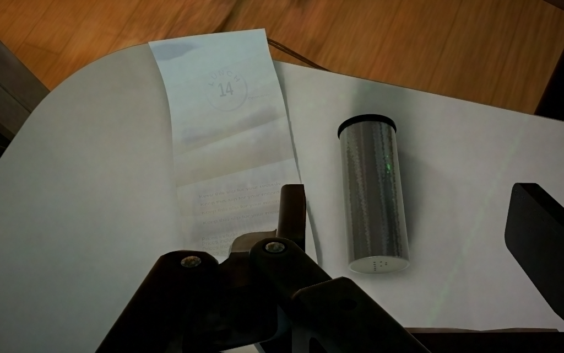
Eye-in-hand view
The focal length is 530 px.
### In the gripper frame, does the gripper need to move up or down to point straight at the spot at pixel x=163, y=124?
down

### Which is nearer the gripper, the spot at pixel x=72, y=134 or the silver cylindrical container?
silver cylindrical container

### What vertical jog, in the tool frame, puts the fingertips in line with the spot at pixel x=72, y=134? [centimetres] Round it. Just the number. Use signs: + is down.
4

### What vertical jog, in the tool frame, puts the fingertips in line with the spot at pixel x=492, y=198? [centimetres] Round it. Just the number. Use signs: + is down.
5

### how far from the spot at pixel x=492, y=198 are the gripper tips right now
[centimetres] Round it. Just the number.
15

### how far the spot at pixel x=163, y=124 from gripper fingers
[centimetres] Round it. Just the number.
23

